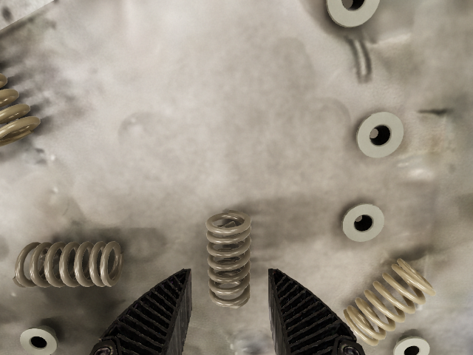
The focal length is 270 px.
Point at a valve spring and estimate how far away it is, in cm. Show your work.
Pixel: (224, 268)
Edge pixels: (228, 213), (228, 306)
Span in the image = 306 - 213 = 93 px
Physical span ≈ 5.4 cm
Distance = focal length * physical span / span in the image = 270 * 5.4 / 93 = 15.7 cm
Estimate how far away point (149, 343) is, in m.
0.096
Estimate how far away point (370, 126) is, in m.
0.144
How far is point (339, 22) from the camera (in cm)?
12.9
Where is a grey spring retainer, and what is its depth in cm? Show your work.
Pixel: (368, 224)
Edge pixels: (341, 222), (384, 222)
Span in the image = 384 - 341 = 43 px
Physical span ≈ 2.6 cm
Distance = focal length * physical span / span in the image = 270 * 2.6 / 43 = 16.3 cm
